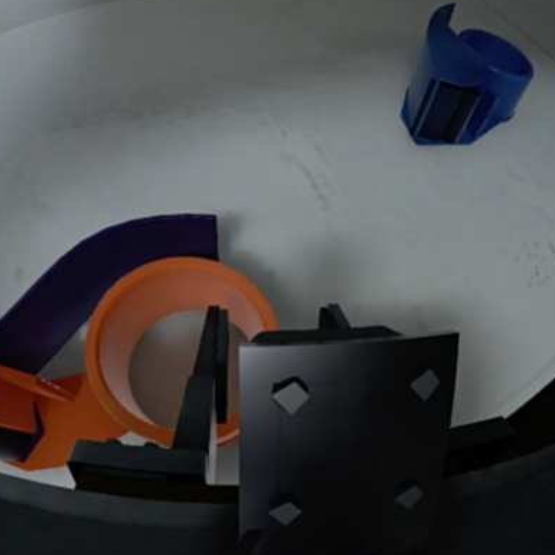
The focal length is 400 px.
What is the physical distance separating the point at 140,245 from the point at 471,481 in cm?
15.4

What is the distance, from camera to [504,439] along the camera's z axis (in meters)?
0.074

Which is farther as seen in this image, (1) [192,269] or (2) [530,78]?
(2) [530,78]

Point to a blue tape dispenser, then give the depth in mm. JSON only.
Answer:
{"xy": [470, 63], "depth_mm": 230}

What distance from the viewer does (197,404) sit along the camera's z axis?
0.092m

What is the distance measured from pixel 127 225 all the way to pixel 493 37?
347mm

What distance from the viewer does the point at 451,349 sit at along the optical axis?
0.047 meters

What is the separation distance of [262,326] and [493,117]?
277mm

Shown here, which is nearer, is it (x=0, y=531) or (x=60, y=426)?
(x=0, y=531)

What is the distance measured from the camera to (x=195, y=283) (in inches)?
6.70

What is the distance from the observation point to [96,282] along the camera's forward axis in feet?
0.566

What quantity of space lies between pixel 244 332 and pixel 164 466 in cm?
12.9

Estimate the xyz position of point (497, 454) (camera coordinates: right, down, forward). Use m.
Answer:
(0.050, 0.042, 0.077)

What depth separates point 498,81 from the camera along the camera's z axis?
25.7 cm

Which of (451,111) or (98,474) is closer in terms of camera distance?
(98,474)

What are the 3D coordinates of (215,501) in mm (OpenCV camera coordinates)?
(-10, 40, 63)

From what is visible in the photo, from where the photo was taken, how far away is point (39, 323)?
151 mm

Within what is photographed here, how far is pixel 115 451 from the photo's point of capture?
6.9 cm
